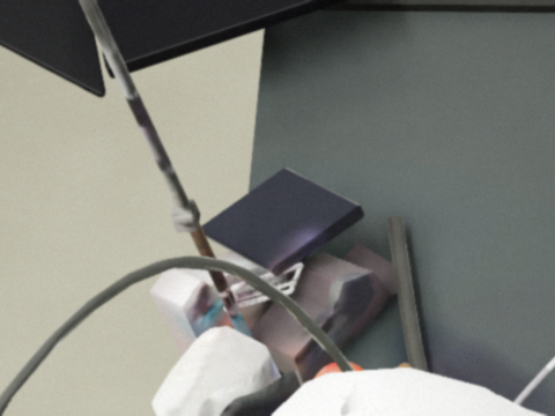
### I'd like the distance from the camera to the surface at [139, 299]. I need it in cm.
287

### Estimate the camera's range to the surface at [87, 347]. I need it in cm.
285

### Less than 50 centimetres between the lens and the surface at [339, 396]? Write 1 for yes and 0 for no.
0

